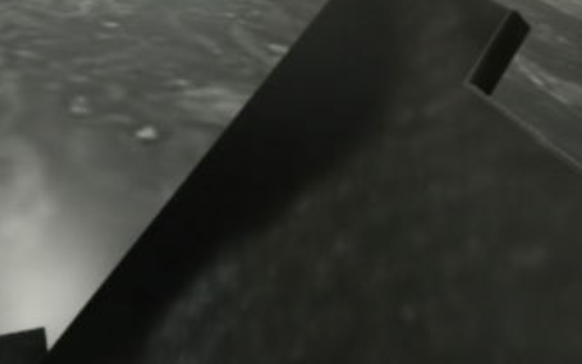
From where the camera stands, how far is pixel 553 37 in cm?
30.0

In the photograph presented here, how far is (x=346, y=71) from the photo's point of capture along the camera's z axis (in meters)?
0.076

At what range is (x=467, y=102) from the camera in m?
0.061

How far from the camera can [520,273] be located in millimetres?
50

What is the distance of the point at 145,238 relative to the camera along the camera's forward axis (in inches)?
3.67

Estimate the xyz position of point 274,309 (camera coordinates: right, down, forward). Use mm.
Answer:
(-2, 13, 68)

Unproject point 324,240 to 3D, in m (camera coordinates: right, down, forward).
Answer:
(0.004, 0.006, 0.067)

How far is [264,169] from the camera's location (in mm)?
80

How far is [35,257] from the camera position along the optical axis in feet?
0.427

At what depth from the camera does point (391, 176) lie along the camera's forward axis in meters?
0.064

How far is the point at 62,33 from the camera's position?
227 millimetres

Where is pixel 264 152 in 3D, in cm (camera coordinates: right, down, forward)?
(-0.3, -0.4, 8.1)
